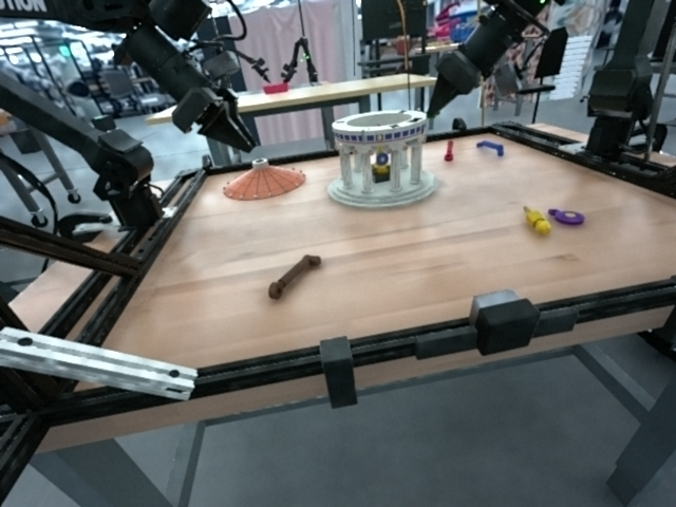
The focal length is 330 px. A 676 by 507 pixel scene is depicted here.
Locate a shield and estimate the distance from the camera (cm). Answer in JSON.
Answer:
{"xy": [566, 220], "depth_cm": 48.8}

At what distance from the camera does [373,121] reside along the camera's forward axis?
699 mm

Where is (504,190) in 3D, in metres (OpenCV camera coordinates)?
(0.318, -0.120, 0.623)

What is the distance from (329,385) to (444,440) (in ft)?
3.068

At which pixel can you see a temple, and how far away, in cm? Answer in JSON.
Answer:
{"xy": [351, 193], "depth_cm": 64.3}

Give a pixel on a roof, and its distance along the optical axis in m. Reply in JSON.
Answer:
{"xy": [283, 183], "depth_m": 0.758}

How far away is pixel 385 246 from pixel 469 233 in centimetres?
13.3

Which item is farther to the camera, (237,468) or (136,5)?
(237,468)

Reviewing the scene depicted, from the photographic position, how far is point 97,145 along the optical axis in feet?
1.627

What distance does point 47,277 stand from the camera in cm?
53.5

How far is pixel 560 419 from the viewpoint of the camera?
1.054 m

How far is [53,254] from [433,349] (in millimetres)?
399

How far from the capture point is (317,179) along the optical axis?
80.2cm

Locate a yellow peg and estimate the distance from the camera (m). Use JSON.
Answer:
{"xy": [536, 216], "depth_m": 0.485}

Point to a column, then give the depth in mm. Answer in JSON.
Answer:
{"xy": [393, 165], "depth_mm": 600}

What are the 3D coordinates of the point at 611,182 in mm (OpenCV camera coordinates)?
(505, -132, 602)

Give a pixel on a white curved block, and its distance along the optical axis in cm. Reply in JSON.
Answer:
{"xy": [386, 132], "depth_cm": 56.1}

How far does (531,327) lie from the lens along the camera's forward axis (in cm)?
29.0

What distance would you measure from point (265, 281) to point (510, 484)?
3.187ft

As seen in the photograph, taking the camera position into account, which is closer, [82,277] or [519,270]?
[519,270]

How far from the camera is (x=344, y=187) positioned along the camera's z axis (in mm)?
665

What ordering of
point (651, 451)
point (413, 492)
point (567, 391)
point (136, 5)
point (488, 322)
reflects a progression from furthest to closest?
point (567, 391), point (413, 492), point (651, 451), point (136, 5), point (488, 322)

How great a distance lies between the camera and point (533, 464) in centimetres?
95.7
